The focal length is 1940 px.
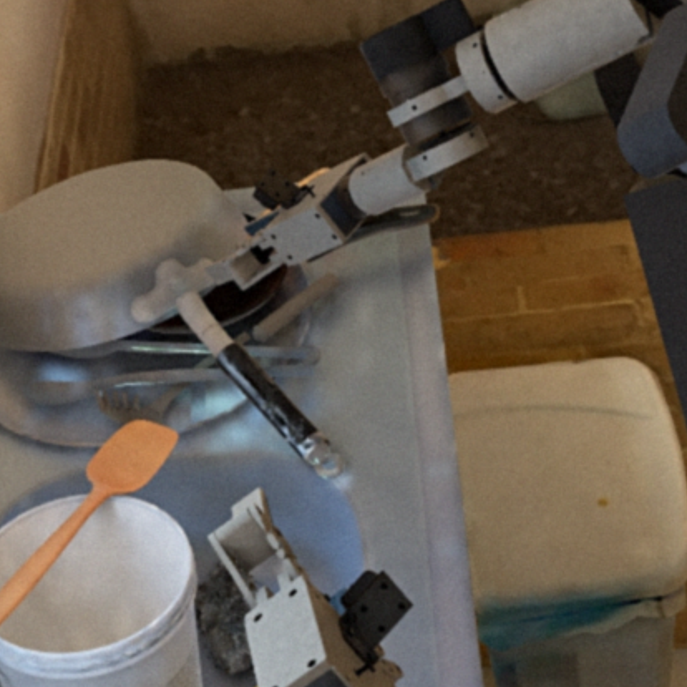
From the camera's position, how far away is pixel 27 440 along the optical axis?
6.016ft

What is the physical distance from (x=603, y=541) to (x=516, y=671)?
0.188m

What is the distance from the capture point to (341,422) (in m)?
1.805

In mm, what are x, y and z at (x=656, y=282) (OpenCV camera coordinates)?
(218, -43, 1382)

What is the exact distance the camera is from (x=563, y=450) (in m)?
2.281

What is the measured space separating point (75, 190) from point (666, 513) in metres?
0.747

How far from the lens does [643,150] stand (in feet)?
3.959

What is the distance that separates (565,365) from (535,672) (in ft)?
1.241

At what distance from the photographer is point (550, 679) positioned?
2261 mm

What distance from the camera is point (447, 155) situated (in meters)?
1.509

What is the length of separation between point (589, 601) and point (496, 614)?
3.95 inches

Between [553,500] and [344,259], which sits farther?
[553,500]

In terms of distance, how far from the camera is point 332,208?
5.316 ft

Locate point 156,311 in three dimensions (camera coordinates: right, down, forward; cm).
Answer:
(-17.7, -3.1, 184.2)

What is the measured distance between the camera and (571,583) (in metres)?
2.142

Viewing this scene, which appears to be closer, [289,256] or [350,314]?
[289,256]

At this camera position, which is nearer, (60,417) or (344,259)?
(60,417)
